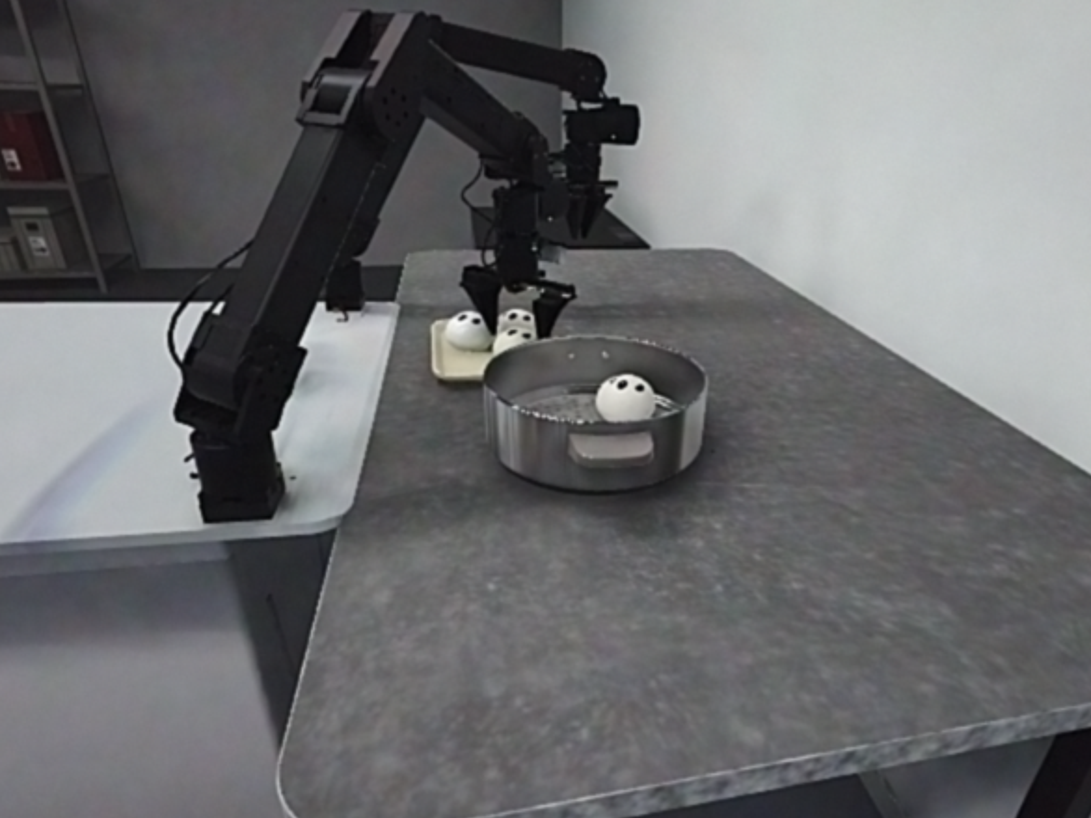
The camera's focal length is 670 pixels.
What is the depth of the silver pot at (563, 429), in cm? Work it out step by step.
True size: about 21.9 cm
Edge pixels: (485, 415), (703, 415)
Apparent size = 703 - 485 = 218 px
Depth = focal length * true size / apparent size = 670 * 21.9 / 218 = 67.3 cm
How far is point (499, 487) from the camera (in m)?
0.66
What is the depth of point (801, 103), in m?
1.29
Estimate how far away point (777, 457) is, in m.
0.73
